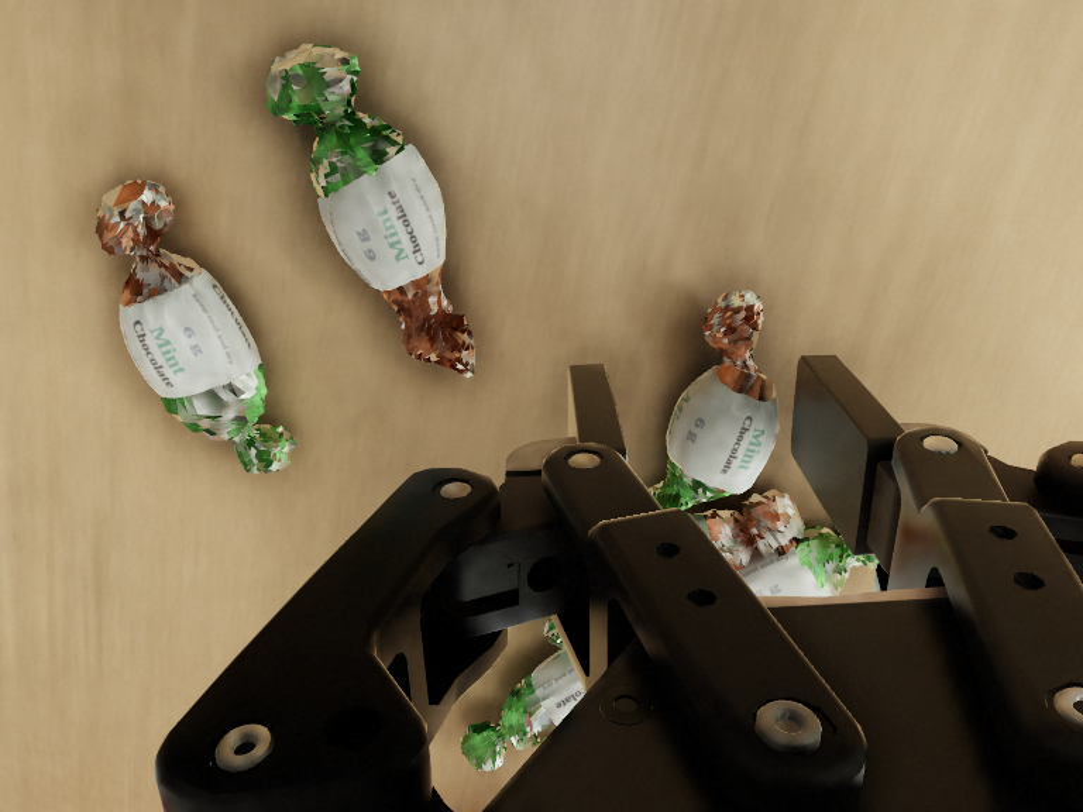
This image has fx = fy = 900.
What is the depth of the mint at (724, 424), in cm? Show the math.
True span ~ 4.2 cm
Edges: (698, 504), (762, 311)
Span in pixels = sqrt((762 - 698)**2 + (504 - 311)**2) = 203 px
Depth = focal length * true span / span in pixels = 900 * 4.2 / 203 = 18.6 cm
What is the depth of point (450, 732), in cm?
22.1
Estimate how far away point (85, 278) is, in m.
0.17
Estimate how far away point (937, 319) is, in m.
0.18
